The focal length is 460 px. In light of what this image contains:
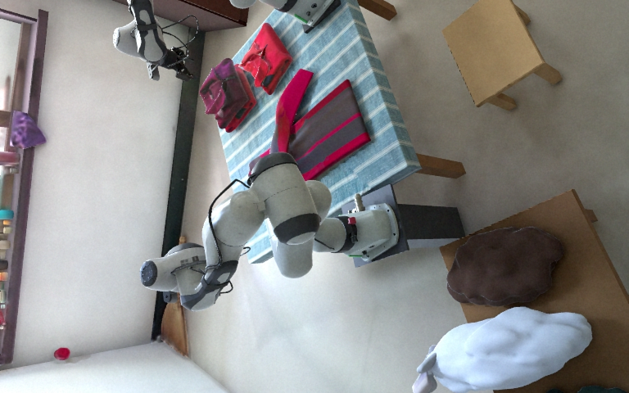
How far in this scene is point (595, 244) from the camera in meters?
1.32

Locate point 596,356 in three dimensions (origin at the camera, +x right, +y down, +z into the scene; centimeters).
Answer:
(79.0, 44.8, 130.2)

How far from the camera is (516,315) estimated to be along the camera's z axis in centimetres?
137.9

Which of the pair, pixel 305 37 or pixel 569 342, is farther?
pixel 305 37

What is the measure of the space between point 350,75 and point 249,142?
64.7cm

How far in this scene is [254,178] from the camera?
104.5cm

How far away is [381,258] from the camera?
1552 mm

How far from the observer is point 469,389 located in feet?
4.85

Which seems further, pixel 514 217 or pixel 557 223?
pixel 514 217

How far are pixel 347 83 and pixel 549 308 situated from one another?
39.00 inches

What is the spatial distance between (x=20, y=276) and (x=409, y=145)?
244.9 cm

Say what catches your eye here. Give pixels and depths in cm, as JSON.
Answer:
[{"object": "dark brown lumpy mound", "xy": [498, 264], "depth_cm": 140.4}, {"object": "purple rag", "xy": [24, 130], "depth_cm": 264.1}, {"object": "folded maroon jacket", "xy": [229, 92], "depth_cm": 209.2}, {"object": "low stool", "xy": [499, 39], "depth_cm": 157.1}]

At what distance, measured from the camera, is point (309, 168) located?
180.4 cm

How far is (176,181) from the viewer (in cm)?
334.6

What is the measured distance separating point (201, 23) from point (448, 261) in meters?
2.36

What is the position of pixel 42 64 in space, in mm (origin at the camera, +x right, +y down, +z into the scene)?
(-1557, -759, 2667)

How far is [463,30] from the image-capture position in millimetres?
1671

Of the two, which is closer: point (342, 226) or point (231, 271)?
point (231, 271)
